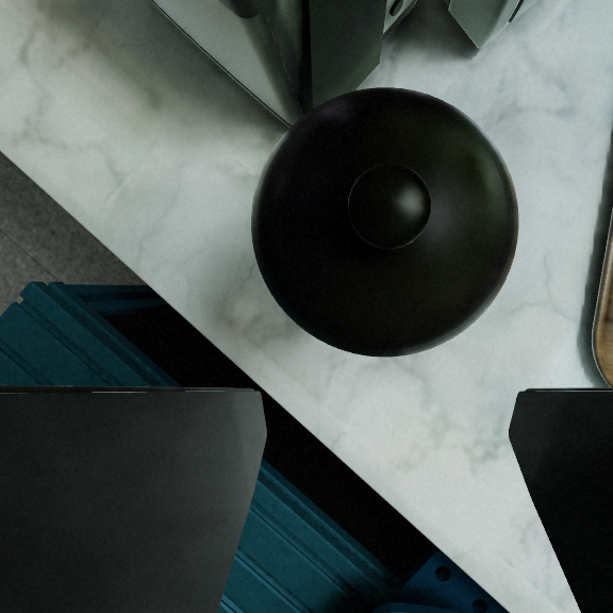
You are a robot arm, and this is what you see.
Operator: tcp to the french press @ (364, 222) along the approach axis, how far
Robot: 2.2 inches.
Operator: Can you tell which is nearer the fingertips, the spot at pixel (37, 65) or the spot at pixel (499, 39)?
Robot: The spot at pixel (499, 39).
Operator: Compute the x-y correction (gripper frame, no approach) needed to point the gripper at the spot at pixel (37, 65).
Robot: Left by 9.9 inches, up by 1.7 inches.
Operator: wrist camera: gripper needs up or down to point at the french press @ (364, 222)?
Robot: Up.
